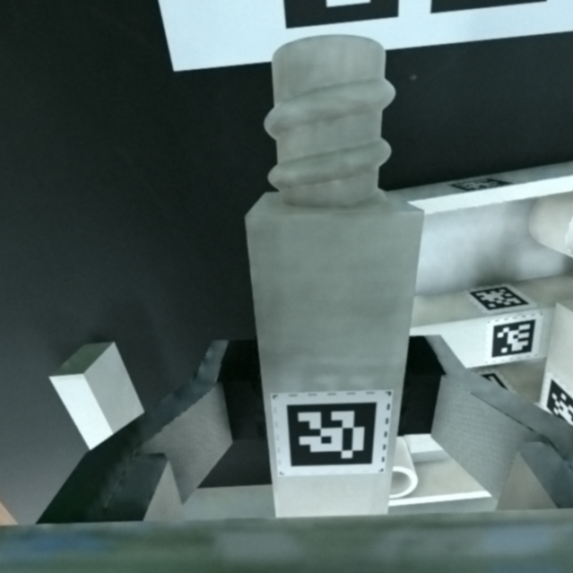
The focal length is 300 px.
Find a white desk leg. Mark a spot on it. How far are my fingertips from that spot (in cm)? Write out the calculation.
Where the fingertips would meet: at (326, 359), depth ≈ 8.4 cm
White desk leg: at (334, 233), depth ≈ 5.1 cm
Forward = object depth - fingertip depth = 5.1 - 8.4 = -3.3 cm
Right of the fingertips ≈ -0.1 cm
Down from the fingertips ≈ -3.0 cm
Distance = sqrt(forward^2 + right^2 + down^2) = sqrt((-3.3)^2 + (-0.1)^2 + (-3.0)^2) = 4.5 cm
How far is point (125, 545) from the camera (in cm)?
3.0
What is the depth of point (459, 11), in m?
0.127
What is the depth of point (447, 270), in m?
0.167
